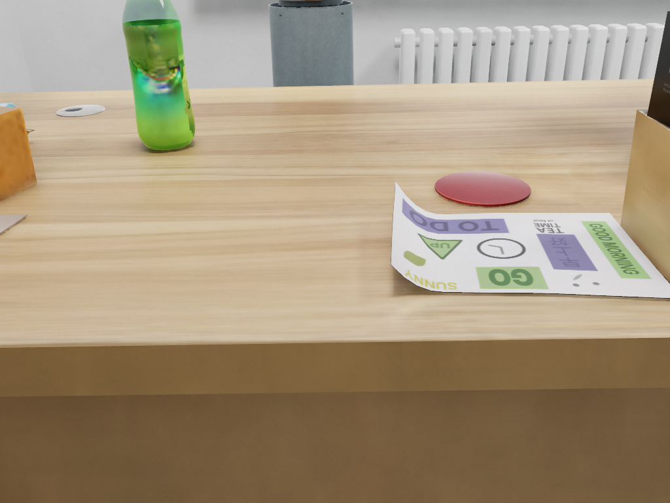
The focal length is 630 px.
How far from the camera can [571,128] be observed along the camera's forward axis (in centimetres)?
77.6

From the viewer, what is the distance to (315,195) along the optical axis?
59.0 cm

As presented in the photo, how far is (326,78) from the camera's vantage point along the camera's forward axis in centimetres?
119.4

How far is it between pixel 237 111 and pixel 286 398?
558 millimetres

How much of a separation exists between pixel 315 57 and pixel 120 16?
3.771ft

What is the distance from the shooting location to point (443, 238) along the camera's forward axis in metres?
0.494

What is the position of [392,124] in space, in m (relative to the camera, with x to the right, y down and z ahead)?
(0.074, -0.164, 0.812)

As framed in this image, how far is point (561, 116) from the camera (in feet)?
2.719

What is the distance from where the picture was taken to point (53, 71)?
2106 millimetres

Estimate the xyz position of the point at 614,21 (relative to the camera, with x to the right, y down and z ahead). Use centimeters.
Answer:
(90.0, -74.0, 202.7)

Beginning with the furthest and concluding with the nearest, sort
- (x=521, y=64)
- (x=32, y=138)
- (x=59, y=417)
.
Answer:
(x=521, y=64) > (x=32, y=138) > (x=59, y=417)

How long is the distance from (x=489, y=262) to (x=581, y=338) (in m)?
0.100

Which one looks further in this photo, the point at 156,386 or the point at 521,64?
the point at 521,64

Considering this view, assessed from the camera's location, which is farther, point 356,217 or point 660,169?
point 356,217

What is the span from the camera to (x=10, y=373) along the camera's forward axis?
383mm

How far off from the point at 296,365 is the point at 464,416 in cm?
14.4

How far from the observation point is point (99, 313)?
0.408 m
